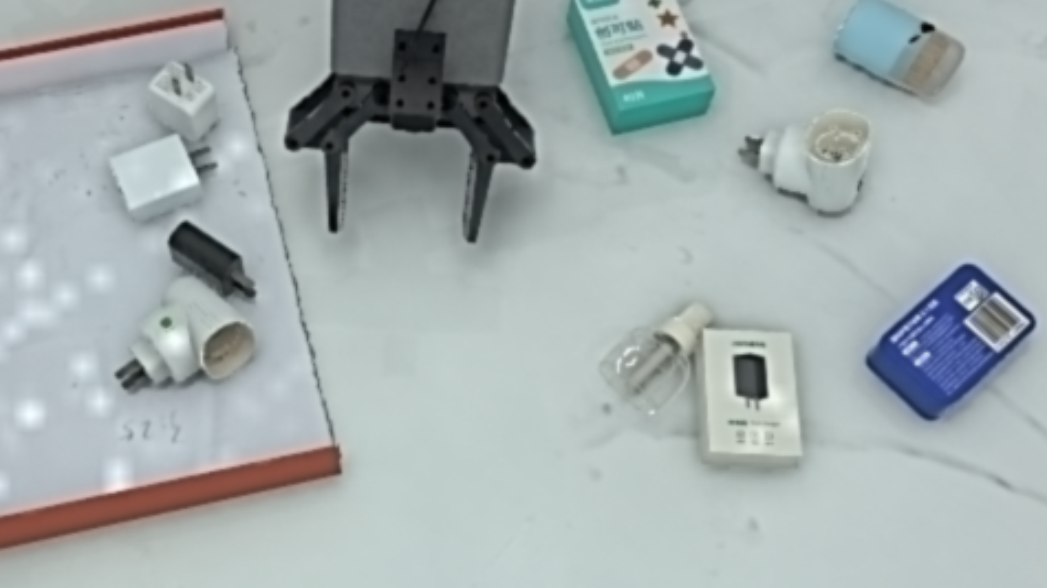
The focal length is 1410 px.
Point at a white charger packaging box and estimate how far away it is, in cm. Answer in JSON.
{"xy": [750, 426], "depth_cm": 82.0}
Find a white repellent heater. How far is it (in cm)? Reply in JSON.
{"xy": [829, 161], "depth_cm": 87.5}
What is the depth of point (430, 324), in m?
0.874
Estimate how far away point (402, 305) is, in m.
0.880
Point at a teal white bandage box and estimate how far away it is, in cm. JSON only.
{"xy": [651, 29], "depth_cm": 93.8}
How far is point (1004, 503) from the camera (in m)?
0.826
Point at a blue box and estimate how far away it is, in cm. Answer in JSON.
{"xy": [922, 360], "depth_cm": 83.2}
